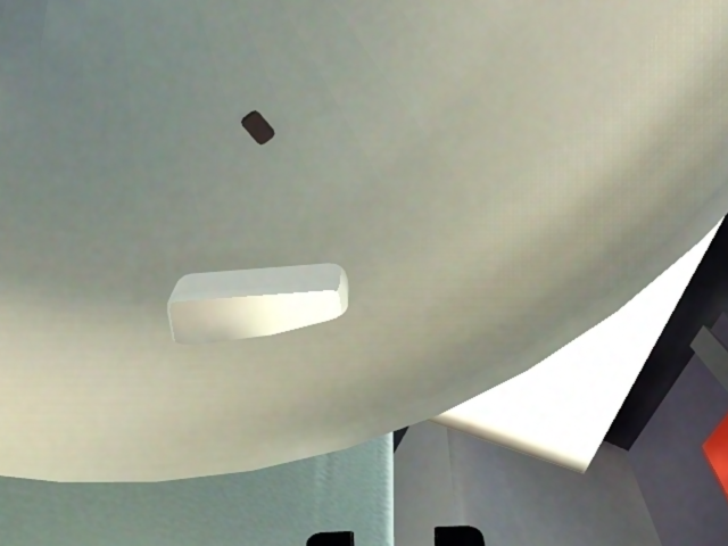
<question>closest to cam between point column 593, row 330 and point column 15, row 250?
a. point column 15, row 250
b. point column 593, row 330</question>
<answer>a.</answer>
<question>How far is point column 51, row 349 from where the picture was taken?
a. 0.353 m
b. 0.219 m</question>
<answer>b.</answer>
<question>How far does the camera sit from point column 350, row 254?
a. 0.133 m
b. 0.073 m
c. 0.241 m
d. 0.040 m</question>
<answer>c.</answer>
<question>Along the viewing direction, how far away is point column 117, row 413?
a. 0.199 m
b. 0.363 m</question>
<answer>a.</answer>
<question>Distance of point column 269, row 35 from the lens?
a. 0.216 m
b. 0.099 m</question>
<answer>a.</answer>
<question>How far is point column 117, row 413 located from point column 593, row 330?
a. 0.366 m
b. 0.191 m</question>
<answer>b.</answer>
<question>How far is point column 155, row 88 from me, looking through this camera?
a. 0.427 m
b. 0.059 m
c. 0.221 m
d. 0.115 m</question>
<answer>c.</answer>
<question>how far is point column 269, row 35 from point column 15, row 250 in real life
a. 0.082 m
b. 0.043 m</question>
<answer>a.</answer>
